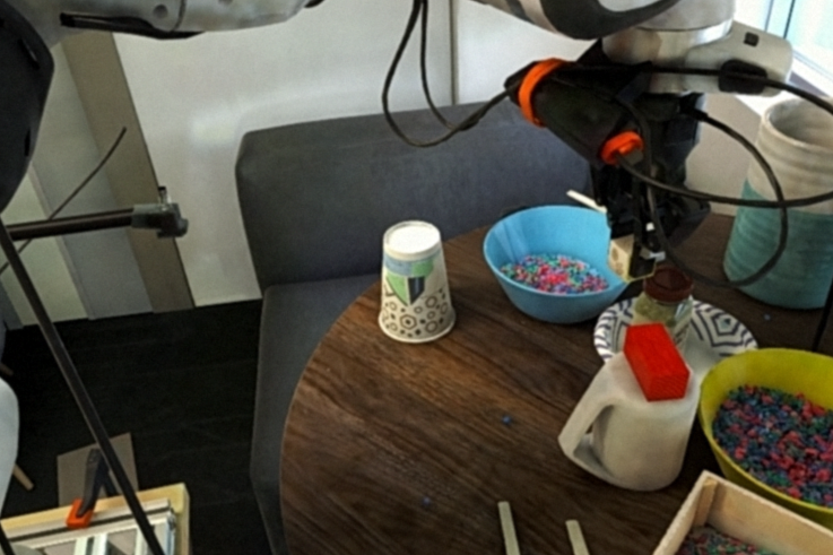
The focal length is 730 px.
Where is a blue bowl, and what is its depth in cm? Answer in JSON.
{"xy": [566, 239], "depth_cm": 89.3}
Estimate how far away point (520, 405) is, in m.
0.726
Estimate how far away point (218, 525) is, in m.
1.849
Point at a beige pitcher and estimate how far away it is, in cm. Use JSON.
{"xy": [619, 406], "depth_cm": 58.9}
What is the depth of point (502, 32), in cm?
210.1
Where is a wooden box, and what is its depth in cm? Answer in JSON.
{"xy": [765, 522], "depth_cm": 55.5}
